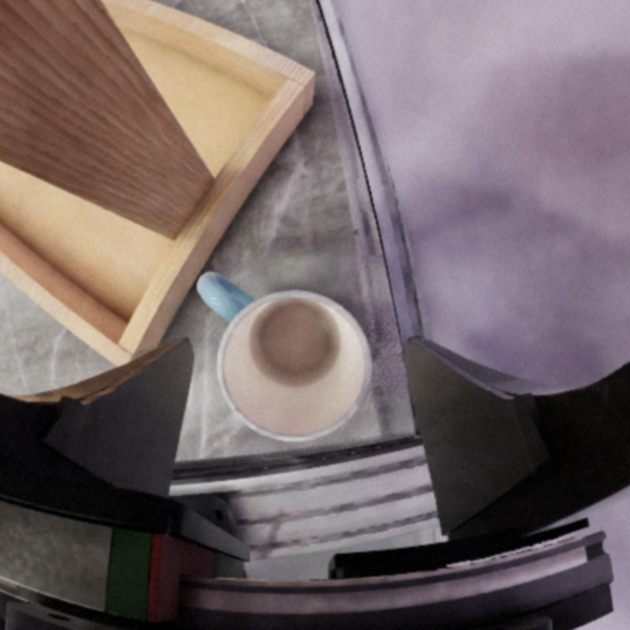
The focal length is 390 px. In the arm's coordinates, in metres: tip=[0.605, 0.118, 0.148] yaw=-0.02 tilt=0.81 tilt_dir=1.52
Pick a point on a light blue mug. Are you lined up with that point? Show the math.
Light blue mug: at (293, 379)
Going straight down, the gripper lands at: (296, 309)
Offset right in the picture ≈ -0.004 m
Offset up in the picture ≈ -0.051 m
Picture right, in the arm's axes = (cos(yaw), sin(yaw)) = (cos(-0.02), sin(-0.02)) = (1.000, -0.020)
Picture up, in the arm's axes = (-sin(yaw), cos(yaw)) = (0.020, 1.000)
Move = offset right × picture right + offset up × picture up = -0.004 × (1.000, -0.020) + (-0.051) × (0.020, 1.000) = (-0.005, -0.051) m
Goal = tip + move = (0.605, 0.118) + (-0.005, -0.051) = (0.600, 0.067) m
Length of the move = √((-0.005)² + (-0.051)²) = 0.051 m
Lined up (within 0.02 m)? 0.051 ≥ 0.02, so no
